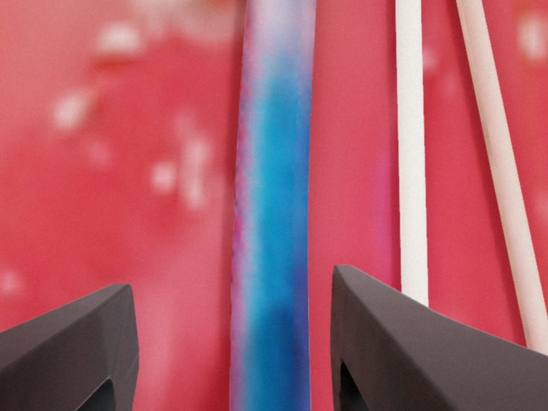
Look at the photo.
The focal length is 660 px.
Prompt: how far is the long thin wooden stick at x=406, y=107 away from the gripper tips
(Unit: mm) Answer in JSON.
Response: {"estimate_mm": 50}

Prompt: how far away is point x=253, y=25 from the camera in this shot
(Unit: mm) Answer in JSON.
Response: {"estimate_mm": 118}

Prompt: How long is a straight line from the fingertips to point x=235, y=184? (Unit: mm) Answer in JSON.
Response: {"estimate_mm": 27}

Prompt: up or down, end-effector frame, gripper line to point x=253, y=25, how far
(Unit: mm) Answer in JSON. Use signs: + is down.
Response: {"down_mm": -35}

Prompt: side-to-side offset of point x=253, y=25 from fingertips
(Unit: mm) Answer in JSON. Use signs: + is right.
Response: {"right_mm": 2}

